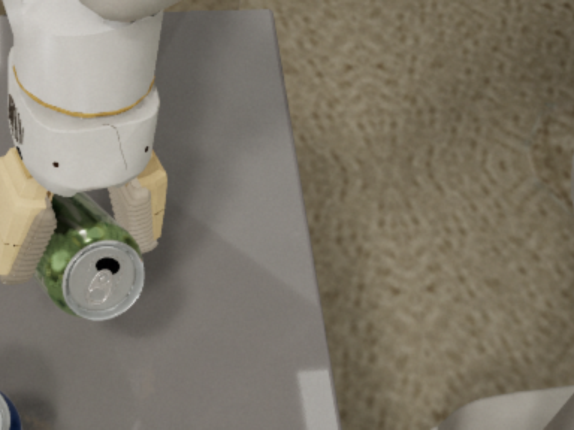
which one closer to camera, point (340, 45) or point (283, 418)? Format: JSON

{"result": "point (283, 418)"}

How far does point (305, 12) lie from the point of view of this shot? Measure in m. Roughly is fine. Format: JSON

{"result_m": 2.2}

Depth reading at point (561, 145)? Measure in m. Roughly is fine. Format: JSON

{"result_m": 2.1}

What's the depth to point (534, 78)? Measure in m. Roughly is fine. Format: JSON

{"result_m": 2.2}

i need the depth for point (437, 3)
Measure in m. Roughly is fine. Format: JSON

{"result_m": 2.3}

